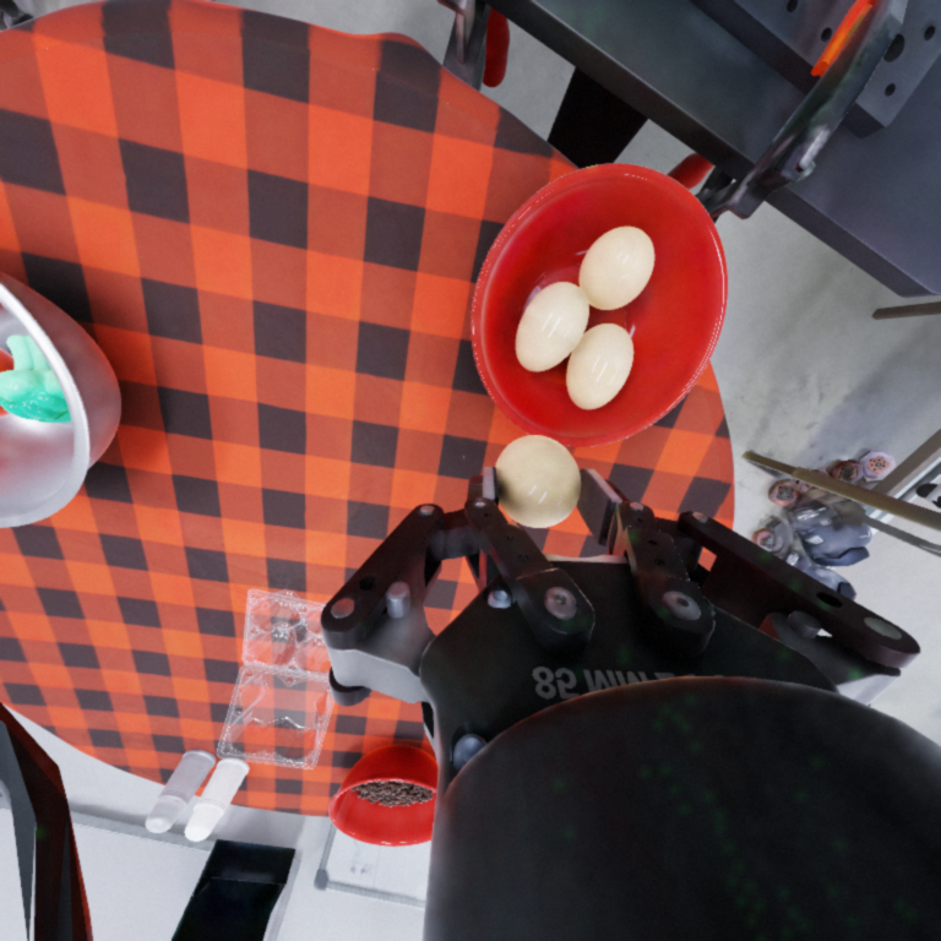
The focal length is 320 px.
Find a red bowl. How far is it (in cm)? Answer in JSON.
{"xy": [363, 815], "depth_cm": 45.2}
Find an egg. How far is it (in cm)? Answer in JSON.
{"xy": [532, 469], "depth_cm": 14.4}
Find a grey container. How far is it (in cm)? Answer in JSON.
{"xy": [194, 771], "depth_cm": 42.9}
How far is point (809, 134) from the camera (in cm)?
16.6
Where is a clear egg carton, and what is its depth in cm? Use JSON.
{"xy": [294, 703], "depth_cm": 39.3}
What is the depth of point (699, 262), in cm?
20.2
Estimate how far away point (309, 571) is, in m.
0.339
